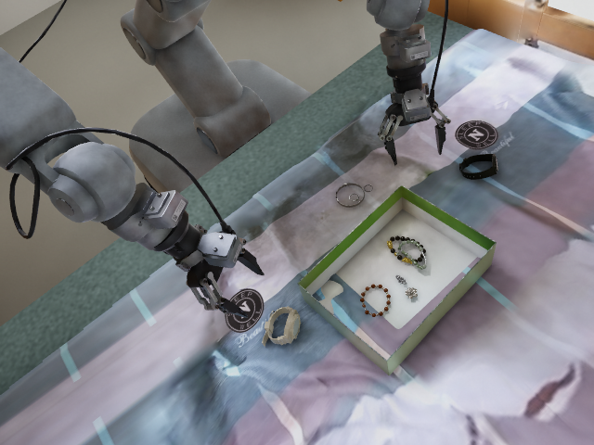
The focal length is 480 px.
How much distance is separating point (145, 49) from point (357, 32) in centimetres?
108.7

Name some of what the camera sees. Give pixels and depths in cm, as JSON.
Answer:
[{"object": "beige watch", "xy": [292, 328], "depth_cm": 81.5}, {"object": "open green box", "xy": [408, 215], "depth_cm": 93.9}, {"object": "black band watch", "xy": [472, 177], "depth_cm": 94.9}]

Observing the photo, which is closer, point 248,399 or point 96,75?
point 248,399

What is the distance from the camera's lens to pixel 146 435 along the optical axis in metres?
0.794

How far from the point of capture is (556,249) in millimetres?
835

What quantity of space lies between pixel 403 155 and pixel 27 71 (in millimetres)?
699

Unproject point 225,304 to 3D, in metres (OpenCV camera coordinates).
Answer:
(-0.104, 0.121, 0.712)

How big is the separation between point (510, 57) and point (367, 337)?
2.519 ft

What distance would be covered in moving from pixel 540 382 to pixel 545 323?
3.96 inches

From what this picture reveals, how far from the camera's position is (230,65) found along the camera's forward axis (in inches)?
68.08

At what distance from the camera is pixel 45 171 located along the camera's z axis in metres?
0.555

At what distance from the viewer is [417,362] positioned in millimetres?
773

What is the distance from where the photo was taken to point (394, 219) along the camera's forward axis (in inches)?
37.04

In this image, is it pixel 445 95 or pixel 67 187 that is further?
pixel 445 95

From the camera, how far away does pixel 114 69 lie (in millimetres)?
2332

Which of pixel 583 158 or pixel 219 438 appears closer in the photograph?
pixel 219 438

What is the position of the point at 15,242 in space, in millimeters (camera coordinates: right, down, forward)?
(-1047, 74, 1800)

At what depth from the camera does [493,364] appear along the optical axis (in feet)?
2.432
